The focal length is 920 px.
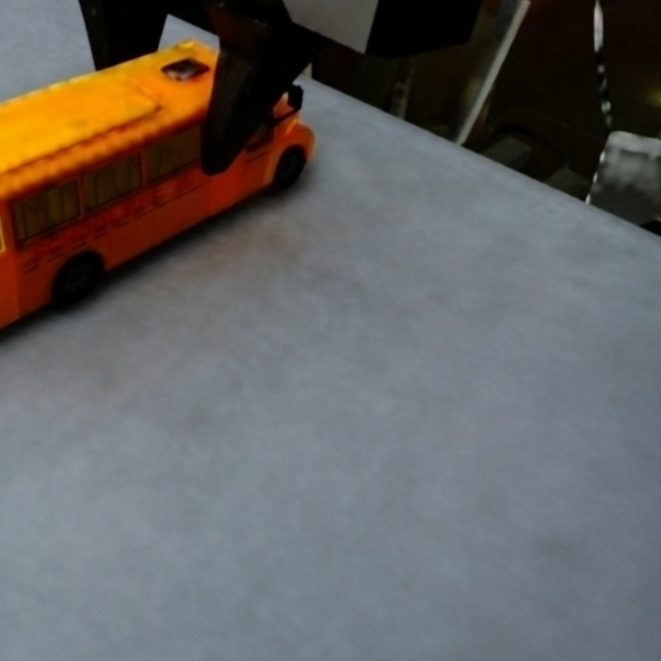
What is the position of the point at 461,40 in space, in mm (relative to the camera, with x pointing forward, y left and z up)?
(286, -42, 92)

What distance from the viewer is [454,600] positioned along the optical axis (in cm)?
24.8

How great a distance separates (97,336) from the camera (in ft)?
1.00

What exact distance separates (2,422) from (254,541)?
8.4 cm

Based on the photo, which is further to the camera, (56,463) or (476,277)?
(476,277)

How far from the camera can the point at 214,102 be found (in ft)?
1.02

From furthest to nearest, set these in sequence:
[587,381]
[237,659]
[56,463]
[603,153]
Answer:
[603,153], [587,381], [56,463], [237,659]

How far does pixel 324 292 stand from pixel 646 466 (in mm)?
126

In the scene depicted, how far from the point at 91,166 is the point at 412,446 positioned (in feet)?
0.44

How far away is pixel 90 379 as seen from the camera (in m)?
0.29

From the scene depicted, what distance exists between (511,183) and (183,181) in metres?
0.16

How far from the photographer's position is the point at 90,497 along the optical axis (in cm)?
25.8

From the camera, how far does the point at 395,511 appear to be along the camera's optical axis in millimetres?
267

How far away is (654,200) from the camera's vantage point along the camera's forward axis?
692 millimetres

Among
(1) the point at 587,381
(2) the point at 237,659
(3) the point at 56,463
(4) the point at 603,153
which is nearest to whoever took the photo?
(2) the point at 237,659

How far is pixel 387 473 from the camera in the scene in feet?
0.91

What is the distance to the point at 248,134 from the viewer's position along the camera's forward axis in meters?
0.33

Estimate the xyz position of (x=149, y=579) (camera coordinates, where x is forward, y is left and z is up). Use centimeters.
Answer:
(24.2, 4.6, -6.4)

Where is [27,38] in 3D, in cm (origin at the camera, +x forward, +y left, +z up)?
(45.7, 15.1, 14.6)

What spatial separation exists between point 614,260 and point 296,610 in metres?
0.21

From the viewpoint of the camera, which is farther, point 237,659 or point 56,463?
point 56,463

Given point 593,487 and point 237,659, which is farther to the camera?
point 593,487

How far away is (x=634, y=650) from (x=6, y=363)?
201 millimetres
